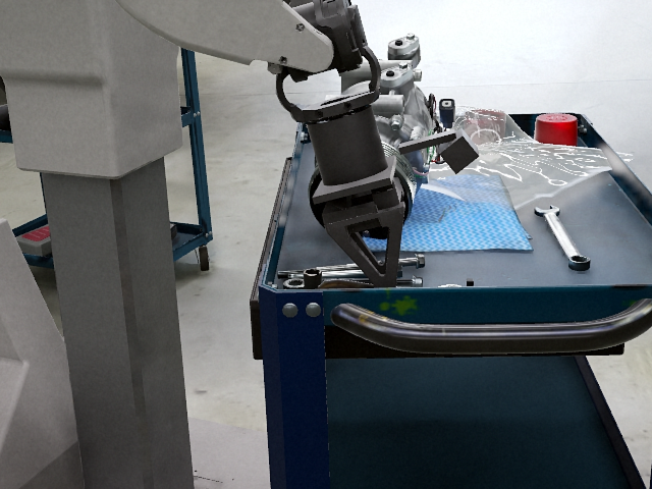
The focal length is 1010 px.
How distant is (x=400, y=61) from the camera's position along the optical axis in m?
1.08

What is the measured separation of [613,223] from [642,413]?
1245mm

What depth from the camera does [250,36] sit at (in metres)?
0.79

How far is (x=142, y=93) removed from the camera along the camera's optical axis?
125.2 cm

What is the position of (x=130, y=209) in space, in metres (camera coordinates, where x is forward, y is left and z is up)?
(1.287, 0.248, 0.045)

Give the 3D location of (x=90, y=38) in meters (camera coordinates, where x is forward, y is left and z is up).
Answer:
(1.158, 0.270, 0.237)

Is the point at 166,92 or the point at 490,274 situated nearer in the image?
the point at 490,274

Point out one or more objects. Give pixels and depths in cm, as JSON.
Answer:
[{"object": "silver combination wrench", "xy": [581, 263], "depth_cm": 94.7}]

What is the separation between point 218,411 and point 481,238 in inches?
53.18

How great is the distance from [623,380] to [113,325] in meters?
1.40

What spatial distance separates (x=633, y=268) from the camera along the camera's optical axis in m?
0.95

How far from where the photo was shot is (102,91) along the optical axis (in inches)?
46.78

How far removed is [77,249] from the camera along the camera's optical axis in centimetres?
131.2

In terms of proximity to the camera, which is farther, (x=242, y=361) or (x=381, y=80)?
(x=242, y=361)

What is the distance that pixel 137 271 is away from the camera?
4.318 ft

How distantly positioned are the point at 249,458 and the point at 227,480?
64 mm

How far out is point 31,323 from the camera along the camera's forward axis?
4.818 ft

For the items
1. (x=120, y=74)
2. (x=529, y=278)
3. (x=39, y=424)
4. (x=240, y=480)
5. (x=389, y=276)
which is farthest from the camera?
(x=240, y=480)
